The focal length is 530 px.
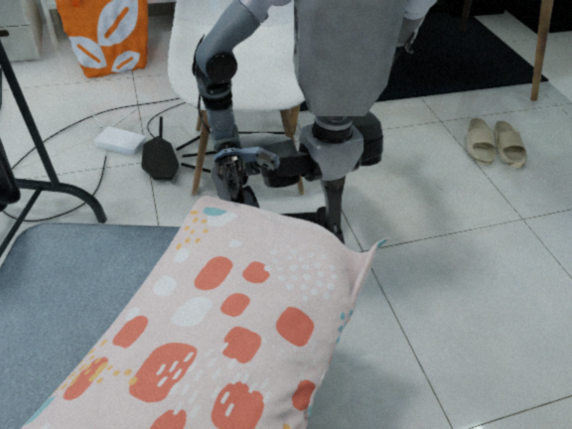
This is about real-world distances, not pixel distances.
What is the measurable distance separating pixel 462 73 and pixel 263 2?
1.781m

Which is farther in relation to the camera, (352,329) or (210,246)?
(352,329)

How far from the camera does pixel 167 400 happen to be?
2.413 feet

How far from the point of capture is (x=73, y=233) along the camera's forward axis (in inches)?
46.03

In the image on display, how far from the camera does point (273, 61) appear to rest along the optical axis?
5.521 ft

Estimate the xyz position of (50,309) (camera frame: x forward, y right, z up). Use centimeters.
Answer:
(102.4, -44.5, -17.9)

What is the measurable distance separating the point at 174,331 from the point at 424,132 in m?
1.611

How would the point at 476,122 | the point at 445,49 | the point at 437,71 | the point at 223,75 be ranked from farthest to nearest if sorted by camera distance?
the point at 445,49 > the point at 437,71 > the point at 476,122 > the point at 223,75

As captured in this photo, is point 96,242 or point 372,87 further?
point 96,242

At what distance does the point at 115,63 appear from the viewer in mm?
2347

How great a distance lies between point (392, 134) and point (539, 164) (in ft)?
1.922

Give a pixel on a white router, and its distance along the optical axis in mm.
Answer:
(112, 139), 1981 mm

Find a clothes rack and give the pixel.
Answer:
(37, 139)

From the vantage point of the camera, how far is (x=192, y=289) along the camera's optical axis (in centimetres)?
88.1

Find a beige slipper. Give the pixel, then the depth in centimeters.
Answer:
[506,133], 207.2 centimeters

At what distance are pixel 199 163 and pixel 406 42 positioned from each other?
0.825m

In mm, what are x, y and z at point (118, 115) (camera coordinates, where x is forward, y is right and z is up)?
(2145, -666, 394)

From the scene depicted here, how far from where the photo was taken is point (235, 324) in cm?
82.7

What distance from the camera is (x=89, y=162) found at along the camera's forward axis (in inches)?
76.11

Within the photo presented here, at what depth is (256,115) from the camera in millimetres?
2188
